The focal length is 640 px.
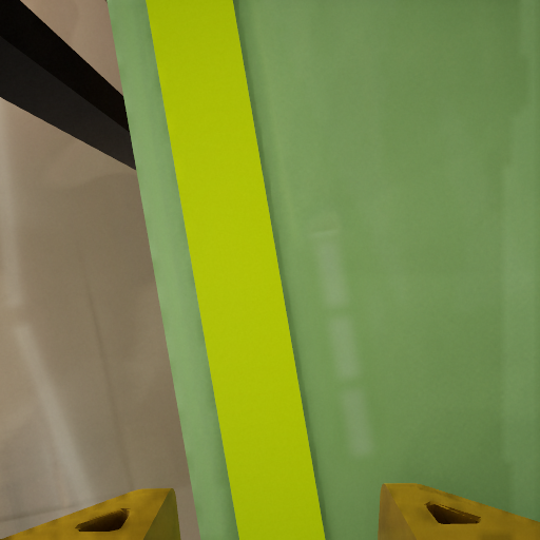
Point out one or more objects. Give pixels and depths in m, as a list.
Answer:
- yellow tape strip (214, 51): 0.136 m

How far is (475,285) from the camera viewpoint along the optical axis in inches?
5.38

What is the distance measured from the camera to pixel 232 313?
0.137 m

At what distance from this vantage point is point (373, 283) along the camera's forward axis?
0.138 m

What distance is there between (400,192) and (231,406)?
0.192 feet

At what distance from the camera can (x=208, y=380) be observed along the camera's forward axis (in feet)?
0.458

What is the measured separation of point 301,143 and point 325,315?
0.037 meters

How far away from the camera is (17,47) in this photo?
37.1cm

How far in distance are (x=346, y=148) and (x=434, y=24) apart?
0.104 ft

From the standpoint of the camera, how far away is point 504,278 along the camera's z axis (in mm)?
136

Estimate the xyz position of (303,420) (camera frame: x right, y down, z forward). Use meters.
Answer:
(0.007, 0.032, 0.137)

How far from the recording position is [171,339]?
5.50 inches

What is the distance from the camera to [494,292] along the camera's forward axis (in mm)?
137

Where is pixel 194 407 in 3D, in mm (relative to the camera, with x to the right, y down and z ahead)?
(-16, 30, 140)

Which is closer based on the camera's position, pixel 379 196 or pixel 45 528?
pixel 45 528

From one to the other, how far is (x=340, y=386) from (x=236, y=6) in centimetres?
8.4

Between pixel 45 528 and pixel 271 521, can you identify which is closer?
pixel 45 528
